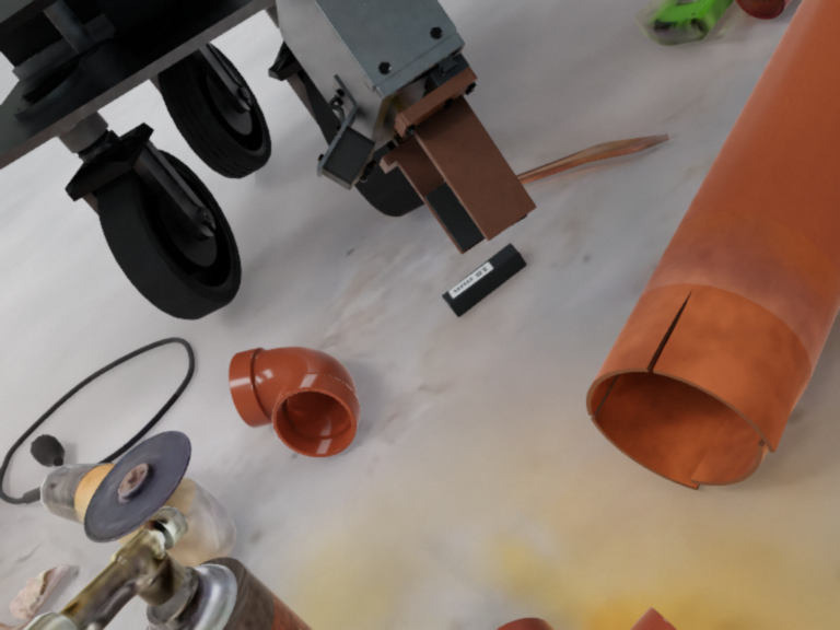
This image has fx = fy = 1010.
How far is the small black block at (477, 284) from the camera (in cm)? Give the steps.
Real size ≈ 7.6 cm
Opposite edges: (449, 307), (519, 253)
Size in pixels = √((519 - 449)² + (307 - 253)²) = 88 px
Depth = focal length × real size / size in pixels = 1010 × 7.6 / 88 = 87.2 cm
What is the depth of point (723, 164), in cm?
64.2
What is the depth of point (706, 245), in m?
0.588
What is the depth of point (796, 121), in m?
0.633
